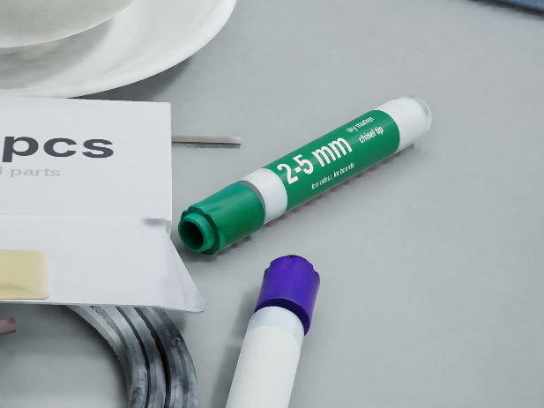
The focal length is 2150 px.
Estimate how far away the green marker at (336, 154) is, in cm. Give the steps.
True size ≈ 1.8 cm
Endpoints: (326, 134), (349, 177)
Size in pixels = √((349 − 326)² + (177 − 134)²) = 49 px
Distance from the camera = focal length × true size ÷ size in pixels = 2150 × 1.8 ÷ 49 = 79.0 cm
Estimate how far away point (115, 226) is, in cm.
70.1
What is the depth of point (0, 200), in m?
0.707
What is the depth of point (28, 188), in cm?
71.4
